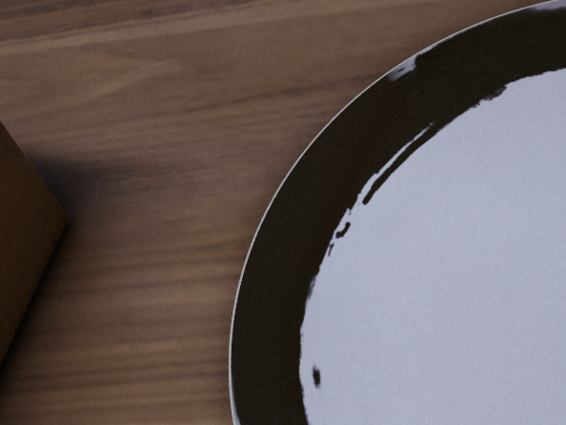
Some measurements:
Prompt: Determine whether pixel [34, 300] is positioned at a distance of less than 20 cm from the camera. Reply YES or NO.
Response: NO

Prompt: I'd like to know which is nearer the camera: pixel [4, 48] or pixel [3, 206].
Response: Pretty sure it's pixel [3, 206].

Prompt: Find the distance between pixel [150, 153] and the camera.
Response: Around 44.0 cm.

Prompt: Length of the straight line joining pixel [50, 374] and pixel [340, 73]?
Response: Somewhere around 16.0 cm.

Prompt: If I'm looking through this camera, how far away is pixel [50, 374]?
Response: 39.9 cm or so.

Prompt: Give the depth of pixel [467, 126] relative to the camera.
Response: Approximately 40.9 cm.

